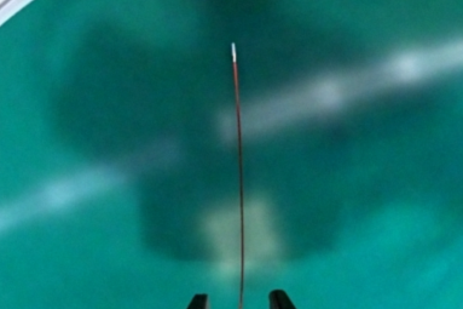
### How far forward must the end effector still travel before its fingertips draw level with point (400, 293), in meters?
0.032 meters

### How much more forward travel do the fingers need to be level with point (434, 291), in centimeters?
2.9 centimeters

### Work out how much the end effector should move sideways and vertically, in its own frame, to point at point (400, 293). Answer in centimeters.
right: 11.1 centimeters, then down: 5.3 centimeters

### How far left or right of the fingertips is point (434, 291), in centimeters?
right: 14.4 centimeters

